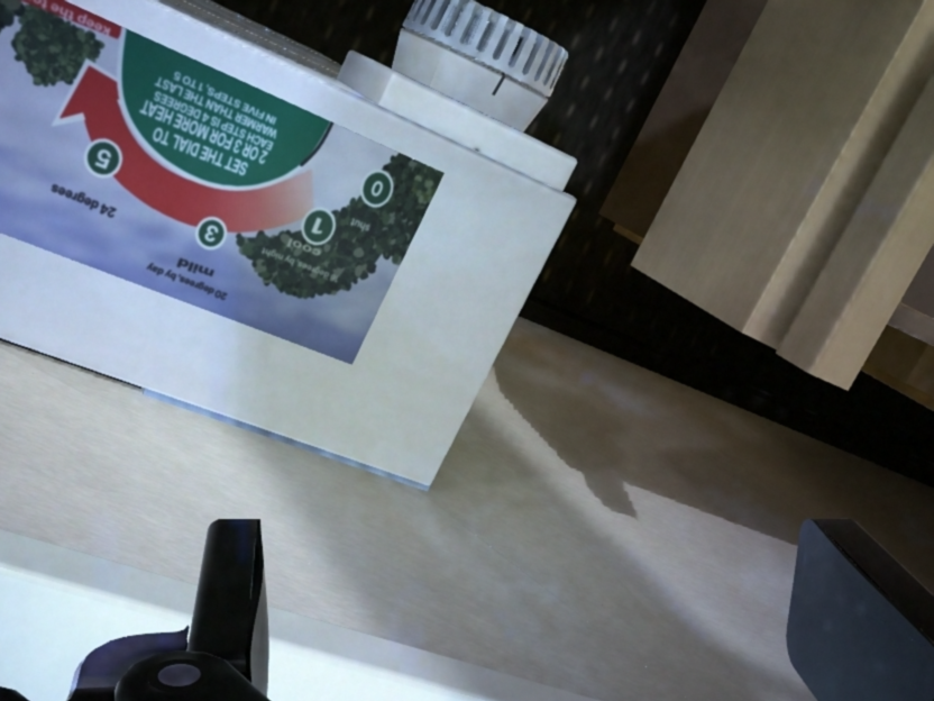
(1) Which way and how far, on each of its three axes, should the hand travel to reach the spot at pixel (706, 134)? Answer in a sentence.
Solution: The gripper-frame move from the fingertips to the spot at pixel (706, 134) is 13.7 centimetres to the right, 2.3 centimetres up and 35.3 centimetres forward.
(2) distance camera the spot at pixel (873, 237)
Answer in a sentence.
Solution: The depth of the spot at pixel (873, 237) is 39.9 centimetres.
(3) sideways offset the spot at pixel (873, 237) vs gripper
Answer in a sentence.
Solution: I need to move sideways to line up with the spot at pixel (873, 237), and the move is 15.6 centimetres to the right.
